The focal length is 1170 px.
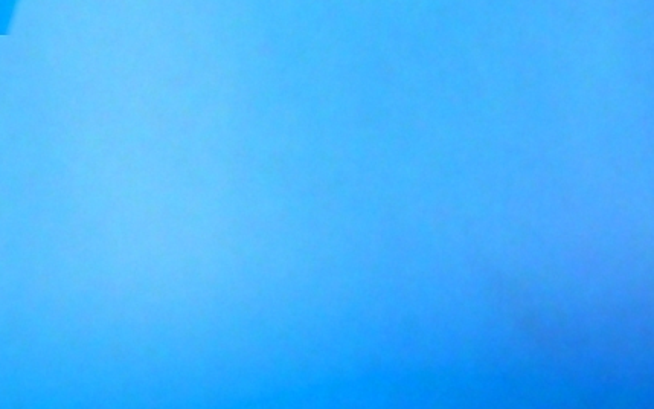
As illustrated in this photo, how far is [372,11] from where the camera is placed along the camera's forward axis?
0.312ft

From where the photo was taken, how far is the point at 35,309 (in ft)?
0.325

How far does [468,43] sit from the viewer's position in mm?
96

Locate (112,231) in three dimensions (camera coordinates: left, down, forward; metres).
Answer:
(0.018, 0.002, 0.098)

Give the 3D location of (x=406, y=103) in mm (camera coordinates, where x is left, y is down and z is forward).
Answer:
(-6, -8, 97)

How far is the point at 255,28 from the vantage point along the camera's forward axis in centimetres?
9.5

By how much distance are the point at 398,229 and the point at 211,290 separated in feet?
0.054

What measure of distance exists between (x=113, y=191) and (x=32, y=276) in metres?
0.010

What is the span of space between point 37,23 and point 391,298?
0.122 feet

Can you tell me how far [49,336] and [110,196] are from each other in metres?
0.013

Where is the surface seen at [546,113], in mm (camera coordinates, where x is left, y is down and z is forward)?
(-18, -7, 97)

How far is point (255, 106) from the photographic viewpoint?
96 mm

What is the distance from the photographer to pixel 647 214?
99 millimetres

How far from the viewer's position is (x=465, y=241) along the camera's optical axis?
3.90 inches

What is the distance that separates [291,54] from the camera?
96 millimetres

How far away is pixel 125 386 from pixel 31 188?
0.019 m

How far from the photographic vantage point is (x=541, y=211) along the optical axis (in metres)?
0.099

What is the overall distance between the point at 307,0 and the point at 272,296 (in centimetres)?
2.5
